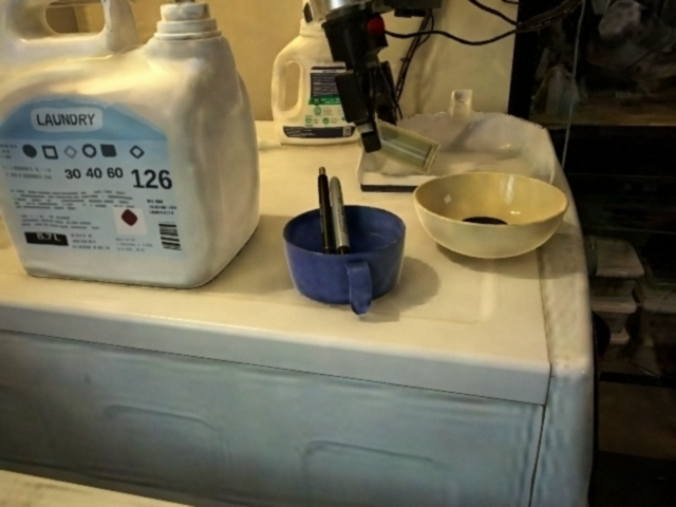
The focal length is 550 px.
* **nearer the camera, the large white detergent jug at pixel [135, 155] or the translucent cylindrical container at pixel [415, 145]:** large white detergent jug
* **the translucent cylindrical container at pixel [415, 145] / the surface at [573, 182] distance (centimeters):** 79.1
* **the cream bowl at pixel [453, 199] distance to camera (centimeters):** 58.7
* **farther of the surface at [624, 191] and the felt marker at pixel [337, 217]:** surface at [624, 191]
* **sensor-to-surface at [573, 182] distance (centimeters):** 134.3
